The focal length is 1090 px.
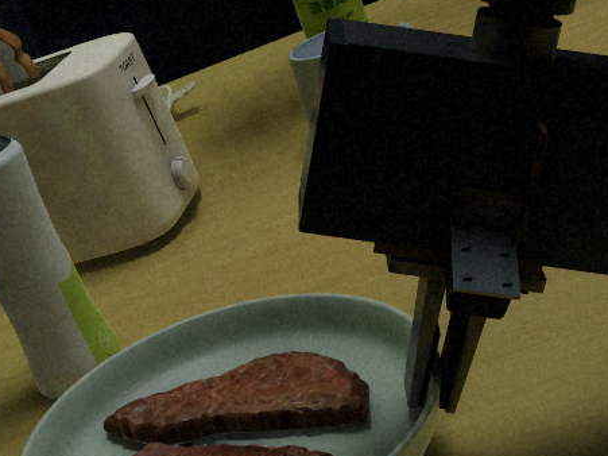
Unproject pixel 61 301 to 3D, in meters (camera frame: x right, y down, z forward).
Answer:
(-0.161, 0.049, 0.713)

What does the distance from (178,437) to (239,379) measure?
0.150 ft

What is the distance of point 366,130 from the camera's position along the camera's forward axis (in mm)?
445

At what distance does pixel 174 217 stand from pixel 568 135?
523 mm

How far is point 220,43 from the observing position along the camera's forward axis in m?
1.894

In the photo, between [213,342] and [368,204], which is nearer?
[368,204]

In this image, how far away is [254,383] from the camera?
56.5 centimetres

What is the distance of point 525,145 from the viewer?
44.8 centimetres

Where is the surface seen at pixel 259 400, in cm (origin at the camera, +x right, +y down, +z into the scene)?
(-2.2, 8.7, 54.8)

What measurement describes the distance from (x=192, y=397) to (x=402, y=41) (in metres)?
0.226

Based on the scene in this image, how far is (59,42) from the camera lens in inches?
71.24

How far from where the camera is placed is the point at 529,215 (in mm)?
452

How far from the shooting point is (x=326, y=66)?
1.425ft

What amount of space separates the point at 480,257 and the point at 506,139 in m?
0.048

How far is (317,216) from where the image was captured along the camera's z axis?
18.09 inches

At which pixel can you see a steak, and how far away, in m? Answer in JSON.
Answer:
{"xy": [297, 386], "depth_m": 0.552}

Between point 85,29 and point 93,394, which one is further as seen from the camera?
point 85,29

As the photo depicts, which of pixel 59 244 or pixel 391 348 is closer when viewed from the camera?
pixel 391 348
